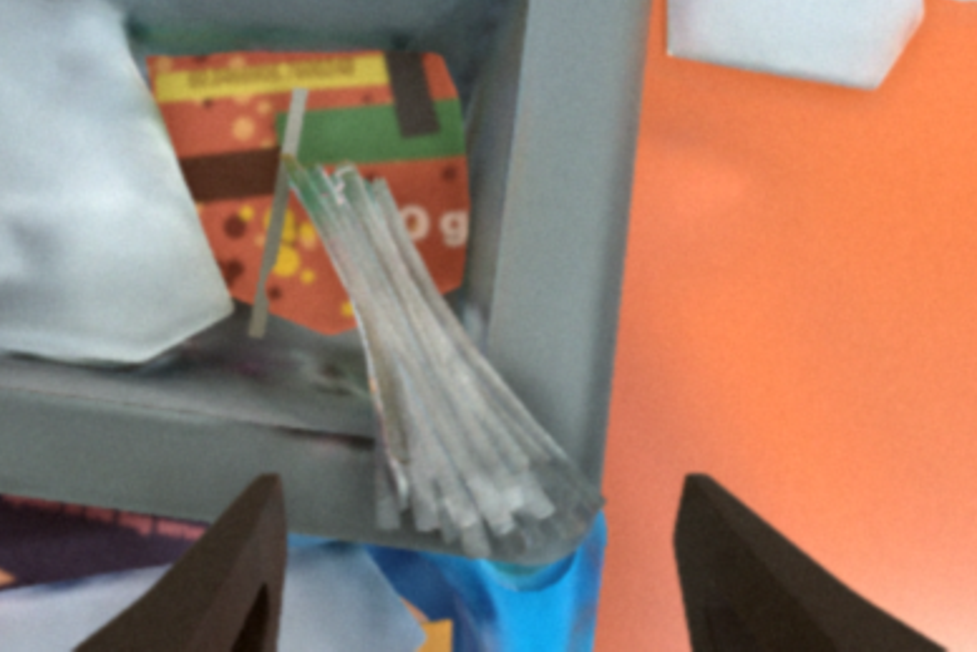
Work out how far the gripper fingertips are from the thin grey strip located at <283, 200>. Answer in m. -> Around 0.107 meters to the thin grey strip located at <283, 200>.
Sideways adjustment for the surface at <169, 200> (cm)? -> I'd say 7.0 centimeters left.
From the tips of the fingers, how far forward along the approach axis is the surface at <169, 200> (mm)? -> The surface at <169, 200>: 96 millimeters.
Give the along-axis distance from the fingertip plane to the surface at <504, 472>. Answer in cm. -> The surface at <504, 472> is 0.8 centimeters ahead.
